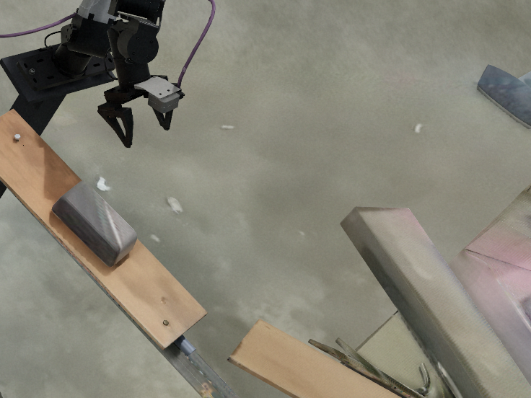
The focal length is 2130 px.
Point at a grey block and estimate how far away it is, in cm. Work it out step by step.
Position in the image: (106, 235)
Edges: (65, 193), (126, 254)
Span in the image = √((126 − 65)² + (254 − 193)²) = 86 px
Physical span ≈ 15.0 cm
Depth = focal length × physical span / span in the image = 2130 × 15.0 / 86 = 371.5 cm
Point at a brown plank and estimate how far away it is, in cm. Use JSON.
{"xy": [296, 360], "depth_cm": 370.0}
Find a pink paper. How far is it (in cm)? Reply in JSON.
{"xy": [516, 245], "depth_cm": 411.7}
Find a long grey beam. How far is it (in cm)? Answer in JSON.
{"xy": [471, 352], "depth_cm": 382.1}
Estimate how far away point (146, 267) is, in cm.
370.3
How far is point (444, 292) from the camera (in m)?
3.892
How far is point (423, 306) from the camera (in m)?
3.840
